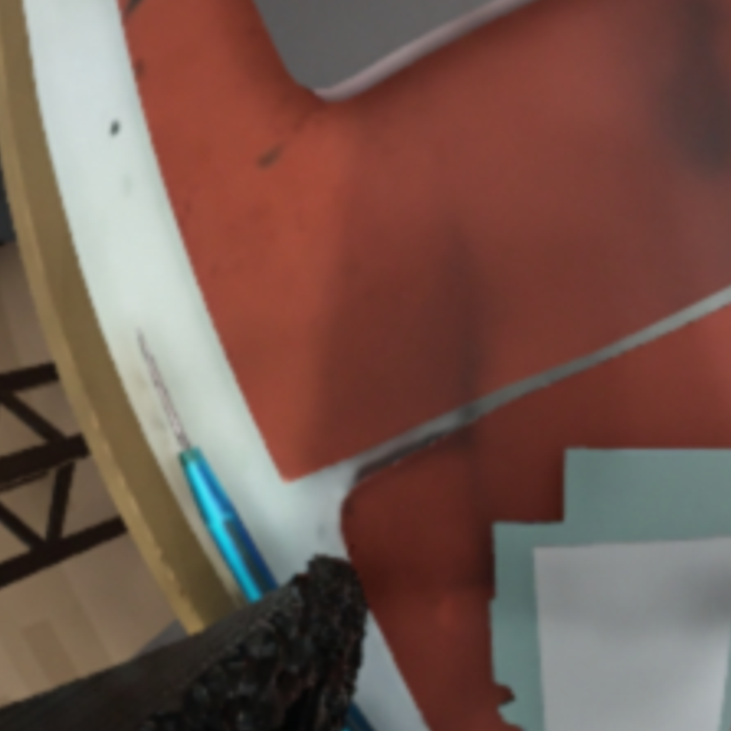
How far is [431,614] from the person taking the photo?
4.25 inches

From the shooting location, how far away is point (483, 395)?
0.101m

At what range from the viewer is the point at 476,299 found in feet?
0.329

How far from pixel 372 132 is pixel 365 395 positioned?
0.145 ft

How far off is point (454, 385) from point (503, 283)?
1.8cm

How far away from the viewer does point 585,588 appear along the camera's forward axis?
96 mm

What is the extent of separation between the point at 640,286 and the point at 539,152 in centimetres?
2.7

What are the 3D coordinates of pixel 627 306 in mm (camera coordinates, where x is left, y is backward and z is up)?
(-41, -93, 9)

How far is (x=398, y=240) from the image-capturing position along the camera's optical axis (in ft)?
0.339

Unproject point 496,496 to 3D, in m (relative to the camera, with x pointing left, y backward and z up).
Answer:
(-0.021, -0.102, -0.022)

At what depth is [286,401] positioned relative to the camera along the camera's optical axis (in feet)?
0.366

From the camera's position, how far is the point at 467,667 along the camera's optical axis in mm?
107

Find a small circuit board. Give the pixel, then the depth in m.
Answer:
(578,637), 0.097 m

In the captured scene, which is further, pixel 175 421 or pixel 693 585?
pixel 175 421

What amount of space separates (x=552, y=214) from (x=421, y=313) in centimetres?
2.6

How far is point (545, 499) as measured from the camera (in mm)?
100
